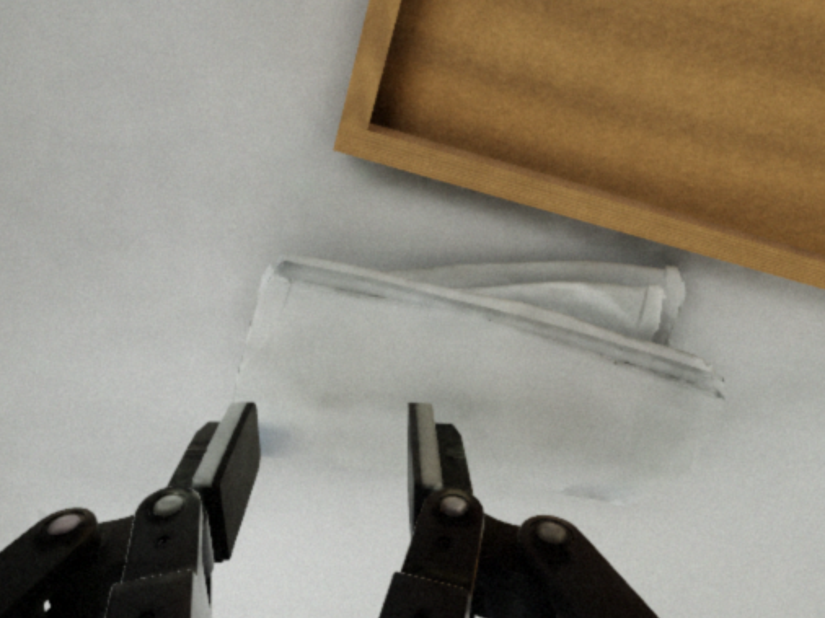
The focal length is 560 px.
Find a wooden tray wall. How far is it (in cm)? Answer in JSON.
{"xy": [581, 198], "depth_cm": 16.5}
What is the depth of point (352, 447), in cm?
20.2
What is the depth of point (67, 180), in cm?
19.1
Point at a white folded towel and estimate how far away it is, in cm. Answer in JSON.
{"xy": [315, 364], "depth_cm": 17.5}
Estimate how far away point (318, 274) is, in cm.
16.1
